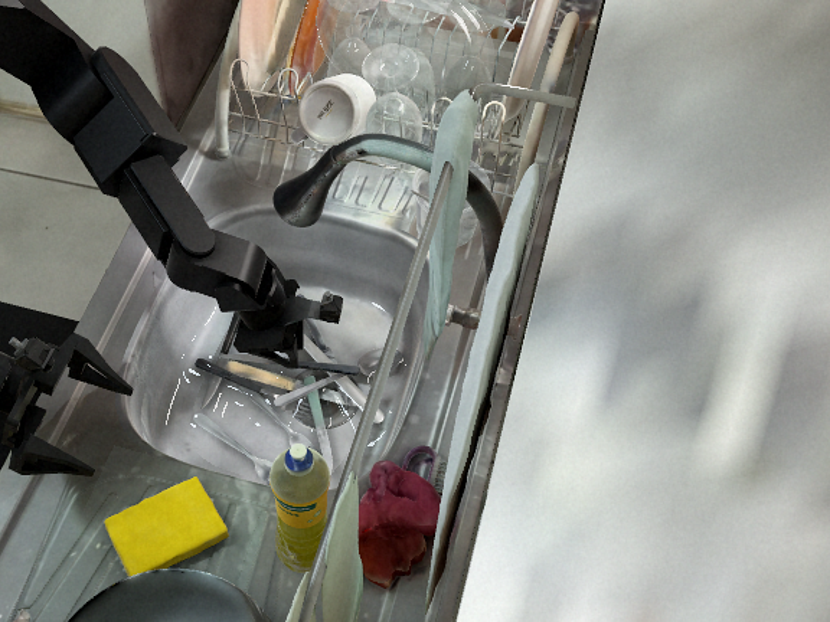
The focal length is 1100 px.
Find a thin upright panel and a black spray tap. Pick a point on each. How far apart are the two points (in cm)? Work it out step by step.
Thin upright panel: at (474, 413), depth ≈ 72.9 cm
Black spray tap: at (296, 199), depth ≈ 109.6 cm
Difference across the image ≈ 21.4 cm
Depth difference = 109.6 - 72.9 = 36.7 cm
Total distance = √(difference across the image² + depth difference²) = √(21.4² + 36.7²) = 42.5 cm
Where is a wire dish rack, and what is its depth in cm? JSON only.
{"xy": [231, 53], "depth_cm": 145.2}
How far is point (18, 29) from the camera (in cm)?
133.3
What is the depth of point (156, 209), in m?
1.302
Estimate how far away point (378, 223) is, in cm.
144.8
